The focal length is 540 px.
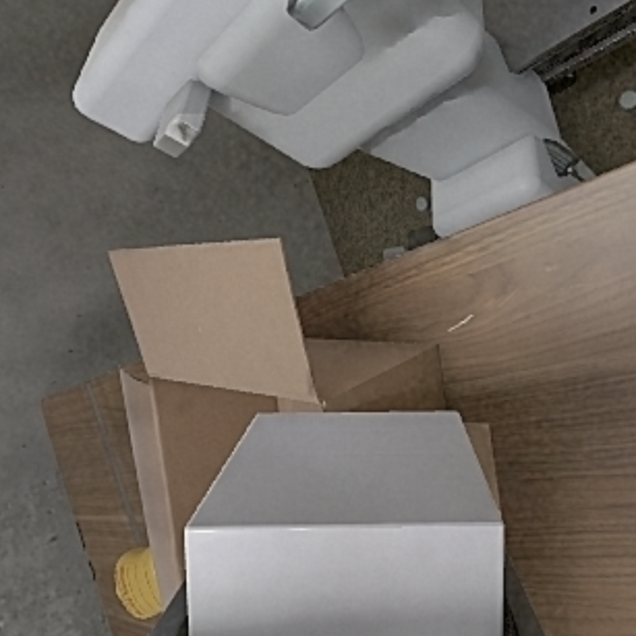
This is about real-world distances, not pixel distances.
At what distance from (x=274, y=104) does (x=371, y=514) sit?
599 millimetres

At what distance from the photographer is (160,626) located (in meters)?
0.125

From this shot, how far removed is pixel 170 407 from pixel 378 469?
1.253 feet

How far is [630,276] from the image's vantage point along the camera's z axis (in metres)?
0.305

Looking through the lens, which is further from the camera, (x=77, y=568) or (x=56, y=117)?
(x=56, y=117)

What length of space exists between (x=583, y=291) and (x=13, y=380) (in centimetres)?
100.1

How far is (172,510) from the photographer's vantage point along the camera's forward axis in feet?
1.629

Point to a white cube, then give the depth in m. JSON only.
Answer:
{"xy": [324, 632], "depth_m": 0.118}

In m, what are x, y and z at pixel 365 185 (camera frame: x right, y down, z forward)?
(0.149, -0.387, 1.505)

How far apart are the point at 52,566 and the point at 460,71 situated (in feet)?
3.356

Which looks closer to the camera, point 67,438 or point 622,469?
point 622,469

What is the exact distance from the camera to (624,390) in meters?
0.325

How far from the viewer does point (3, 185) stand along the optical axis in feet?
3.574

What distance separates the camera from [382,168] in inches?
57.12

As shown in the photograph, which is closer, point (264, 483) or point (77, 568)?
point (264, 483)

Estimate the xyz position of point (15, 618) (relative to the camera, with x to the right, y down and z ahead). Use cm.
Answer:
(-46.7, 47.0, 97.7)

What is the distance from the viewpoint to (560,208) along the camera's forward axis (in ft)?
1.063

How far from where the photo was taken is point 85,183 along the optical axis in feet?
3.910
